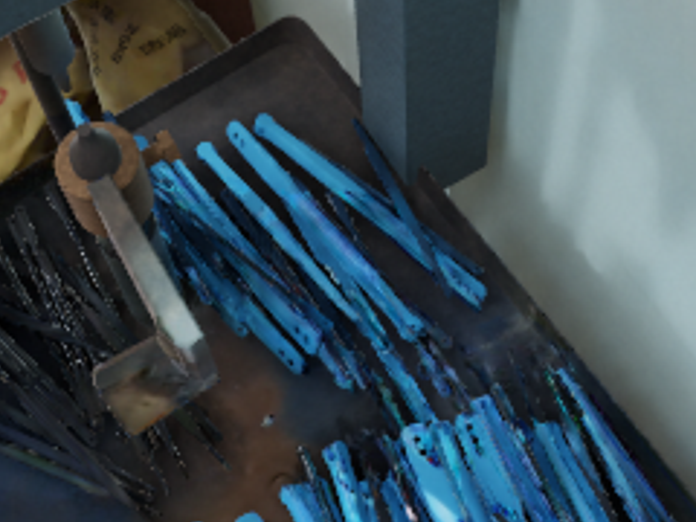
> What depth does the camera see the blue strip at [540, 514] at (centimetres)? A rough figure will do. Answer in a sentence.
The blue strip at [540, 514] lies at roughly 64 cm from the camera.
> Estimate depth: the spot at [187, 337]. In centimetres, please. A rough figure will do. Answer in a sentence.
The spot at [187, 337] lies at roughly 53 cm from the camera.
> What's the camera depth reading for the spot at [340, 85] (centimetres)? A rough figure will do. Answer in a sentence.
The estimated depth of the spot at [340, 85] from the camera is 74 cm.
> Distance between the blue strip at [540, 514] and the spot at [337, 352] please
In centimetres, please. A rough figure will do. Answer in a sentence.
Measured point to point, the blue strip at [540, 514] and the spot at [337, 352] are 11 cm apart.
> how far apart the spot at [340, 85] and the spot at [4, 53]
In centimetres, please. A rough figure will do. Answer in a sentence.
The estimated distance from the spot at [4, 53] to the spot at [340, 85] is 40 cm.
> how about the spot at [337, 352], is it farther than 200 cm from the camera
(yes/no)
no
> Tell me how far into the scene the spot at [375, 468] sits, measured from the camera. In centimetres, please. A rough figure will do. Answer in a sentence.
The spot at [375, 468] lies at roughly 67 cm from the camera.
